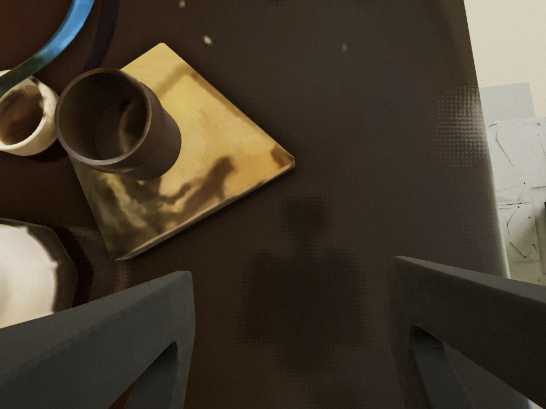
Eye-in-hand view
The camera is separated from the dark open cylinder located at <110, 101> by 14.6 cm.
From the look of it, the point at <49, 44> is 16.8 cm from the camera.
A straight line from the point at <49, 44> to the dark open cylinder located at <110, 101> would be 5.1 cm long.
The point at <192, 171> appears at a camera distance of 15.9 cm.
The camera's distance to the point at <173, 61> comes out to 16.5 cm.
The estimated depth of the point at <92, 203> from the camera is 16.1 cm.
